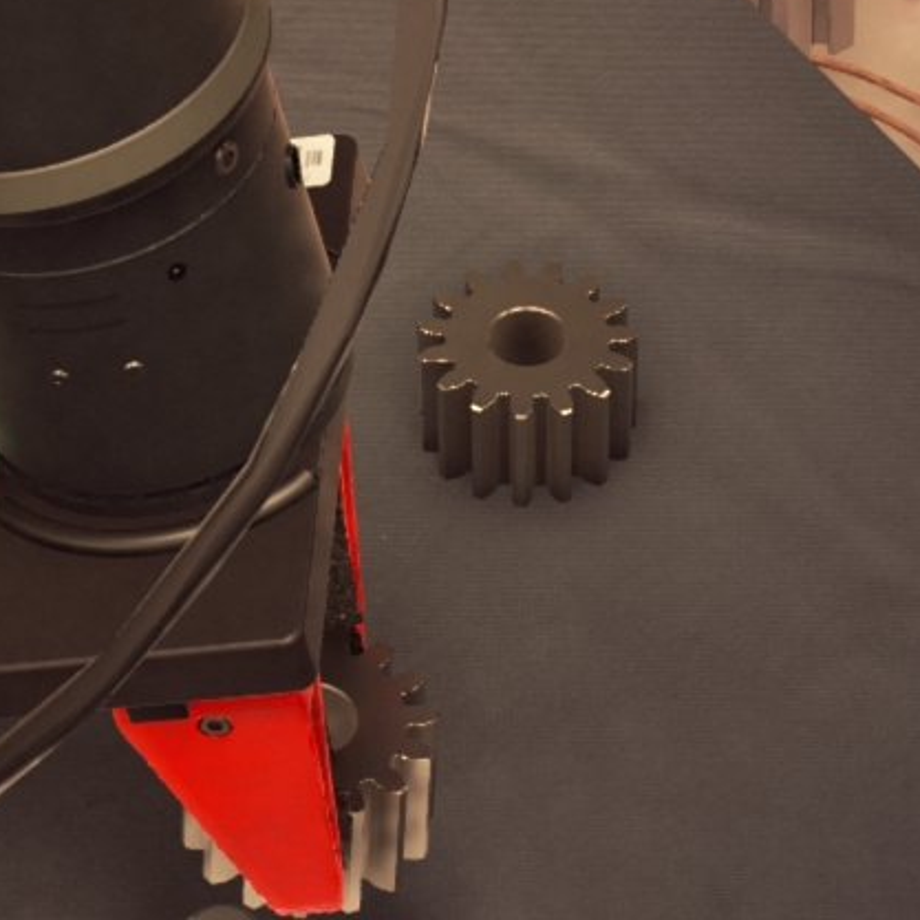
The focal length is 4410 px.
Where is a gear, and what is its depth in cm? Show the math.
Pixel: (508, 354)
Endpoints: (527, 278), (527, 504)
Size in pixels = 504 - 278 = 226 px
Physical size ≈ 4.4 cm
Distance from the camera = focal length · physical size / size in pixels = 4410 · 4.4 / 226 = 85.9 cm
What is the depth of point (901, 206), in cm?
89.7
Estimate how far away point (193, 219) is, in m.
0.610
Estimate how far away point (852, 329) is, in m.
0.874
